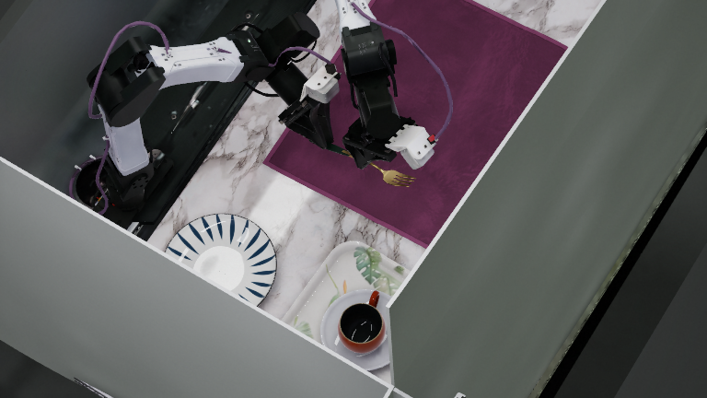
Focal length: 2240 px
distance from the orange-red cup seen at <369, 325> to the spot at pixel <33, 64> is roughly 3 feet
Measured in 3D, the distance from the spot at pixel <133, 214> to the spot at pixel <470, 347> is 3 feet.
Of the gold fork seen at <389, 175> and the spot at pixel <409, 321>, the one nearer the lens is the spot at pixel <409, 321>.
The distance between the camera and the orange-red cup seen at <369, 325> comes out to 13 feet.
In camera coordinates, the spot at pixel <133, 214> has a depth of 13 feet.
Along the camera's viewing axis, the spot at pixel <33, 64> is 14 feet out.
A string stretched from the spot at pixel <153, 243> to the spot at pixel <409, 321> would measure 4 feet.
